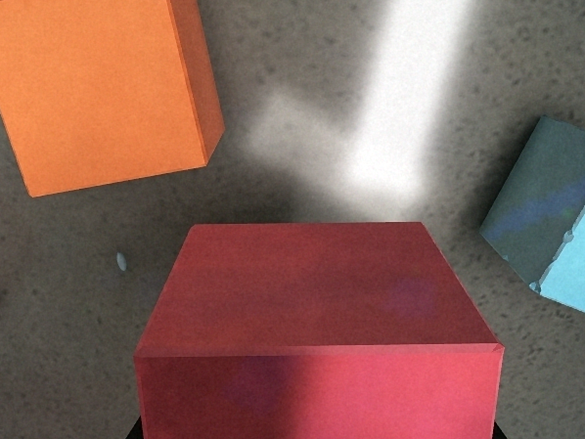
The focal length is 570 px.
<question>Is the spot at [478, 140] further away from the camera than the spot at [88, 46]? True or false?</question>
<answer>true</answer>
<question>Estimate how far the orange block at [129, 91] lies from the spot at [47, 363] in the physical scene.</question>
<answer>156 mm</answer>
<question>Let me know the depth of the spot at [47, 363].</question>
<answer>262 mm</answer>
<question>what is distance of the spot at [560, 330] to the camera</question>
<answer>262 mm</answer>
<question>Depth estimate for the spot at [412, 194], please.</question>
<answer>238 mm</answer>
<question>Which is nearer to us in this shot, the spot at [2, 354] or the orange block at [129, 91]?</question>
<answer>the orange block at [129, 91]</answer>
